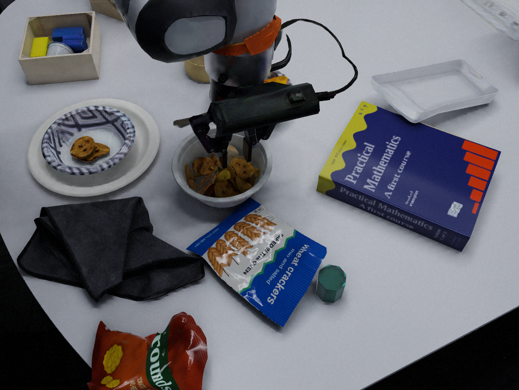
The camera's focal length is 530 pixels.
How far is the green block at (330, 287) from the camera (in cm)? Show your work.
Real span ≈ 5.3 cm
Endpoints: (328, 302), (334, 265)
Apparent span = √((334 - 328)² + (302 - 265)²) = 37 px
Distance from the camera = focal length × real span / apparent span = 530 × 5.3 / 37 = 75.9 cm
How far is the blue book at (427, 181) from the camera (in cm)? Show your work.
Real span ≈ 23.9 cm
Endpoints: (334, 146), (482, 202)
Apparent span = √((482 - 334)² + (202 - 146)²) = 158 px
Distance from the camera = focal length × real span / apparent span = 530 × 23.9 / 158 = 80.2 cm
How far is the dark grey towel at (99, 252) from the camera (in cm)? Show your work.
Real span ≈ 22.7 cm
Endpoints: (17, 262), (171, 245)
Apparent span = √((171 - 17)² + (262 - 245)²) = 155 px
Distance from the camera = focal length × real span / apparent span = 530 × 22.7 / 155 = 77.6 cm
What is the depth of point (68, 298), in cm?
74.6
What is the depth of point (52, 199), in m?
0.848
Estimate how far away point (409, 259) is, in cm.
78.3
